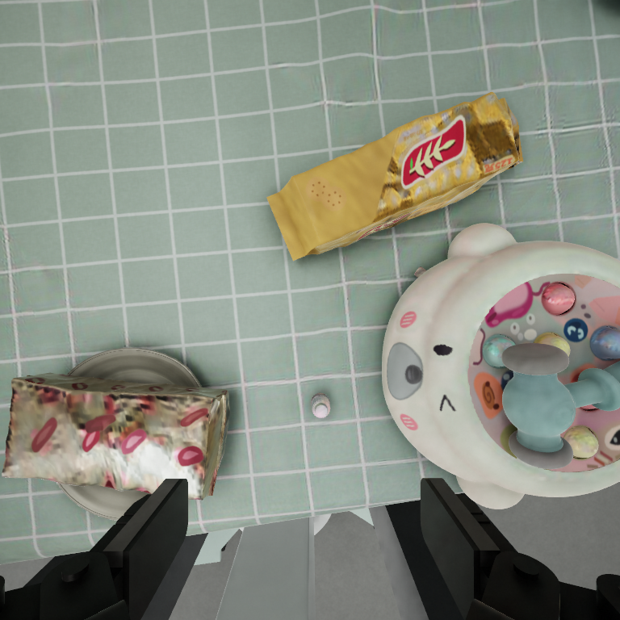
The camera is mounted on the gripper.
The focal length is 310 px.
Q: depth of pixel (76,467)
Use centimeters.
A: 22
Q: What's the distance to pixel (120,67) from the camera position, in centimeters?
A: 27
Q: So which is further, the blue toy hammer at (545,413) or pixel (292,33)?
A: pixel (292,33)
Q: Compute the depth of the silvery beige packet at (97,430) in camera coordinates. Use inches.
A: 9
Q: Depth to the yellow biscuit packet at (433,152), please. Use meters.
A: 0.23
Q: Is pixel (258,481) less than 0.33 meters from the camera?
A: Yes.
